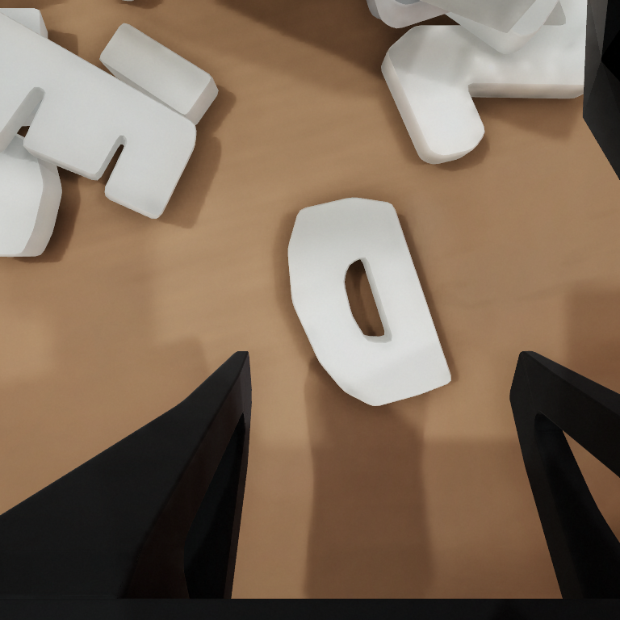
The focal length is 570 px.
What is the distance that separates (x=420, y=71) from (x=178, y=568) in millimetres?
136

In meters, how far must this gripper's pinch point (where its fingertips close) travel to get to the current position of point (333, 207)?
0.05

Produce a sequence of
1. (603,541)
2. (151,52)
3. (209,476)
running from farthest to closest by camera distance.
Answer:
(151,52)
(603,541)
(209,476)

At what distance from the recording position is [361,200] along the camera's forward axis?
0.513ft

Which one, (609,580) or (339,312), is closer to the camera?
(609,580)

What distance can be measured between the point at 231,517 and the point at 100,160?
96 millimetres

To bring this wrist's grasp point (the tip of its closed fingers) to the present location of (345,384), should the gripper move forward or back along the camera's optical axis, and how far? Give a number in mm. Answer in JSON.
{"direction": "forward", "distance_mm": 27}

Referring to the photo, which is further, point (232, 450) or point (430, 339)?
point (430, 339)

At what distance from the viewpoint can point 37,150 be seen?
0.14 metres

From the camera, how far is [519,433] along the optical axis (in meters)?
0.13

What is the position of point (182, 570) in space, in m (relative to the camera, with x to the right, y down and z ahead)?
(-0.016, 0.034, 0.074)

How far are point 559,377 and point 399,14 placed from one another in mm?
89

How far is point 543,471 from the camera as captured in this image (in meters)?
0.12

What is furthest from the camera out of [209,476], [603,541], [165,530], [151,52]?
[151,52]

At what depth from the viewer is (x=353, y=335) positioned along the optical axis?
0.16 meters

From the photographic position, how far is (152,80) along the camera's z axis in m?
0.15

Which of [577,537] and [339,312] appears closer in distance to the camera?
[577,537]

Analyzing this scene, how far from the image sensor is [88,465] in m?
0.07

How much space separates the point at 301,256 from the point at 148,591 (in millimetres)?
108

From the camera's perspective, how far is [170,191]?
154 mm

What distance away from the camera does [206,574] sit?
105 millimetres

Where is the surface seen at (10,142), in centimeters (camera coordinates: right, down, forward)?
(-8.1, -4.5, 15.4)

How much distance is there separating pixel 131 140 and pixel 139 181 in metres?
0.01

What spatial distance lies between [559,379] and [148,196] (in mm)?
110

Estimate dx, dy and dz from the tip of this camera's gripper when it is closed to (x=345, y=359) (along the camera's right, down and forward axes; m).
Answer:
(-0.007, -0.001, 0.026)

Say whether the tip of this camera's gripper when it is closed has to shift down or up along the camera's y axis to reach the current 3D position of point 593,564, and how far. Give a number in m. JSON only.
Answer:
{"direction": "down", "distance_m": 0.032}

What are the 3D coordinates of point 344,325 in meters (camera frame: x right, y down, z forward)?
(0.010, 0.004, 0.159)
